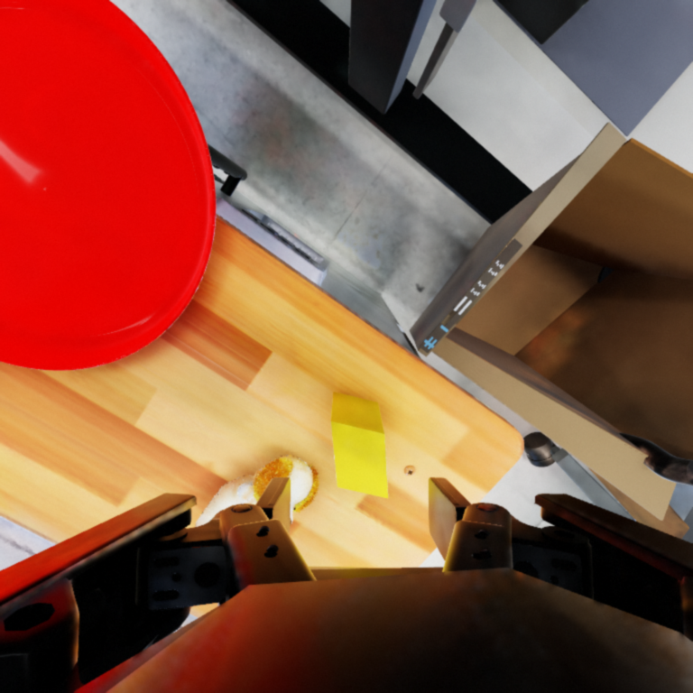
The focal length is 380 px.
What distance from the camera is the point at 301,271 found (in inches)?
12.62

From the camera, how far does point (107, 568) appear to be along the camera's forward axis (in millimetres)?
79

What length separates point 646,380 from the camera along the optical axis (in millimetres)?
534

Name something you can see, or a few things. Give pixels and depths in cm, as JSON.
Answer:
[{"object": "yellow block", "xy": [365, 473], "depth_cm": 20.1}]

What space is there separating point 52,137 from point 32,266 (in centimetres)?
6.8

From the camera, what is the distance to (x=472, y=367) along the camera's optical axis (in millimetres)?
419

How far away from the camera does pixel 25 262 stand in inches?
8.14

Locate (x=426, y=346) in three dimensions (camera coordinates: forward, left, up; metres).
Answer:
(0.381, -0.080, 0.000)

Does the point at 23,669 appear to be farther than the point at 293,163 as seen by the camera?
No

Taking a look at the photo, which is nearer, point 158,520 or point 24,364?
point 158,520

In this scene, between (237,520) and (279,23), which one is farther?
(279,23)

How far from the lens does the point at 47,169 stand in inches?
7.61

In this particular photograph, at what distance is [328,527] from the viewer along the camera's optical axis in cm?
25.8

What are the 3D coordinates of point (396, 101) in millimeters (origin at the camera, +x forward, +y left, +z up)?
(662, -87, 425)

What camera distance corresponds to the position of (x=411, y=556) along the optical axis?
0.265m

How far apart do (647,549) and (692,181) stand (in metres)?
0.413

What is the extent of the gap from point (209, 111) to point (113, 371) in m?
0.654

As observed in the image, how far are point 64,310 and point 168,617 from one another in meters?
0.188
